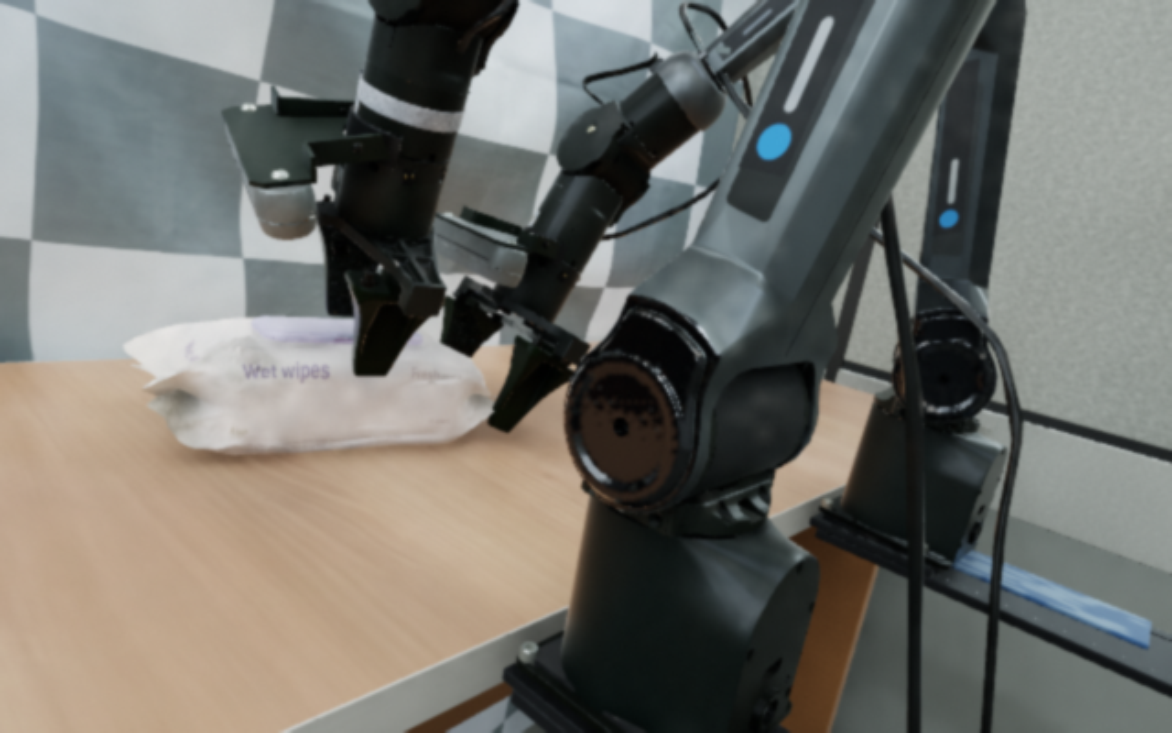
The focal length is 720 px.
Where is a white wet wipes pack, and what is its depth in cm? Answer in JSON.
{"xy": [233, 380], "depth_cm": 43.2}
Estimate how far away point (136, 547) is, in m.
0.334
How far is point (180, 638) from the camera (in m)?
0.280
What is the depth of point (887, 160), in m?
0.228
